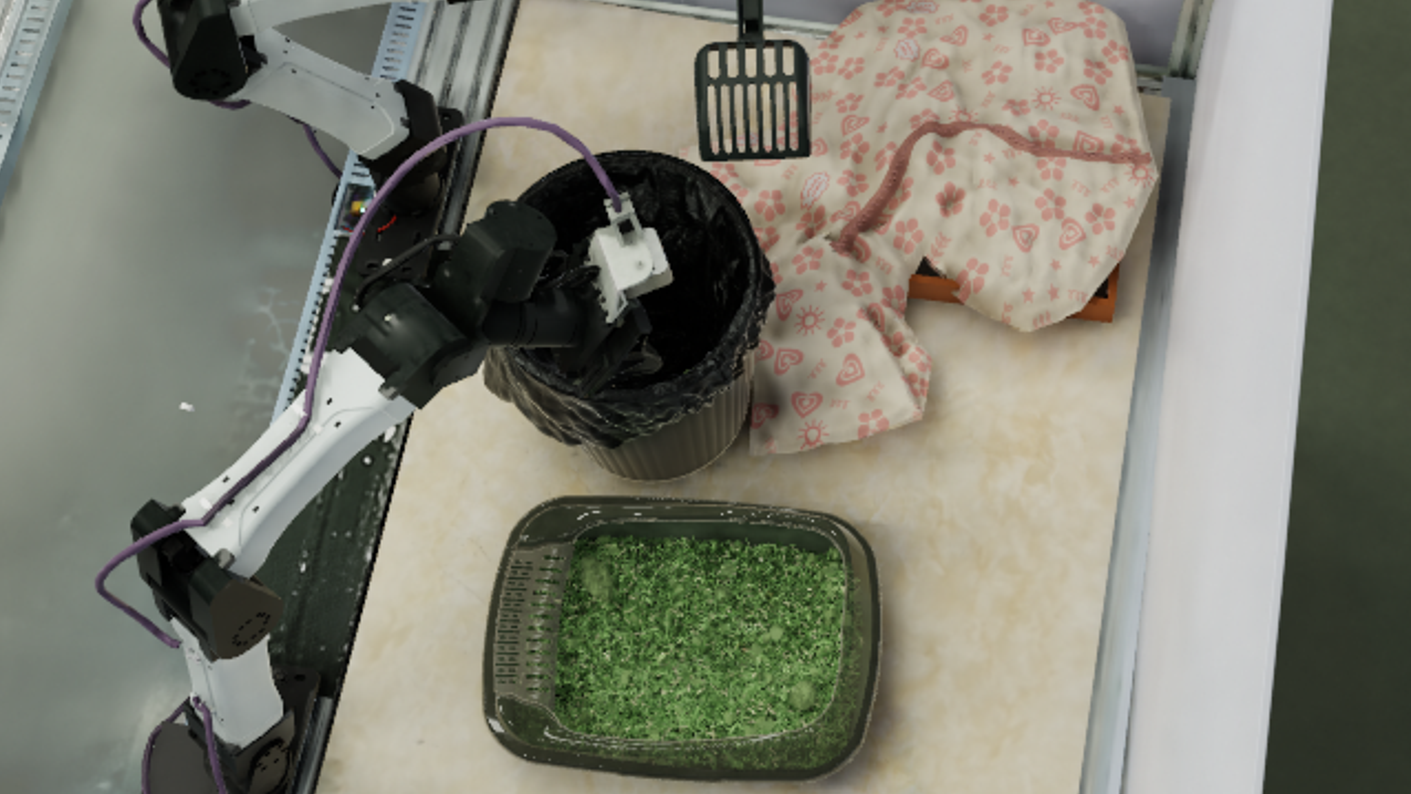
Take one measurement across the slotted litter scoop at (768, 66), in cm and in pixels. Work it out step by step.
Real span ≈ 9.7 cm
Opposite edges: (694, 66), (809, 66)
Apparent span = 809 − 694 = 115 px
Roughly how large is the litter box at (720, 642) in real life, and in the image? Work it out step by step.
Real span ≈ 36.5 cm
Opposite edges: (486, 625), (882, 654)
Apparent span = √((882 − 486)² + (654 − 625)²) = 397 px
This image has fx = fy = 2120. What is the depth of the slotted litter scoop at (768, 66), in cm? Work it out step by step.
Distance from the camera = focal length × real span / apparent span = 2120 × 9.7 / 115 = 178.8 cm
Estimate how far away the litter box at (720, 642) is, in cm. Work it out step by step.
Distance from the camera = focal length × real span / apparent span = 2120 × 36.5 / 397 = 194.9 cm
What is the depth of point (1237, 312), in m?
1.455
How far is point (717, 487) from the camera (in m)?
2.082
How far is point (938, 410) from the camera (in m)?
2.117
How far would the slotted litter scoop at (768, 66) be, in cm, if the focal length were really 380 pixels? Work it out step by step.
Distance from the camera = focal length × real span / apparent span = 380 × 9.7 / 115 = 32.1 cm
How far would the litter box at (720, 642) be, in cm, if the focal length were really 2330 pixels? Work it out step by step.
Distance from the camera = focal length × real span / apparent span = 2330 × 36.5 / 397 = 214.2 cm
